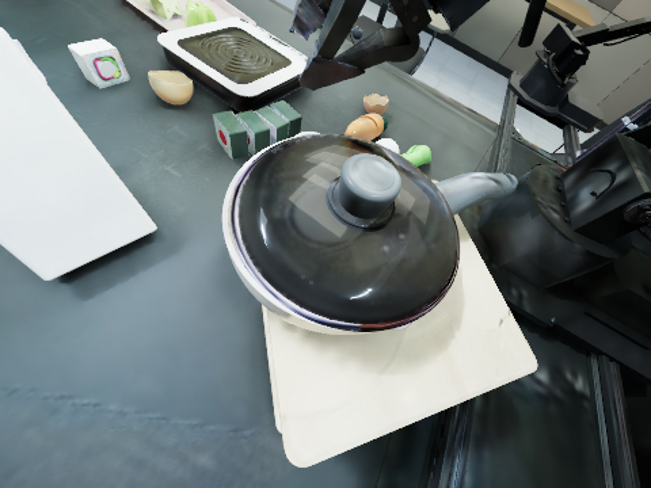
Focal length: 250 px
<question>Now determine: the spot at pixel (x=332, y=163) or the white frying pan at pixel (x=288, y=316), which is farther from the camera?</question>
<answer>The spot at pixel (x=332, y=163).</answer>
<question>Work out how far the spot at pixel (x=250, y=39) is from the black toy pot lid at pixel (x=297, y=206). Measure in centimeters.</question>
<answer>41.7 cm.</answer>
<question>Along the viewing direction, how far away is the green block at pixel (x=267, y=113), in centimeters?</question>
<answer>31.3 cm.</answer>
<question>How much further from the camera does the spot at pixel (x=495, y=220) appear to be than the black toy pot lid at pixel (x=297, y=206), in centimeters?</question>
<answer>16.5 cm.</answer>
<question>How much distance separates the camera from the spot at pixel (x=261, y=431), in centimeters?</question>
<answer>19.2 cm.</answer>
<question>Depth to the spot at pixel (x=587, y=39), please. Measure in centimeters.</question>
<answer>46.7 cm.</answer>
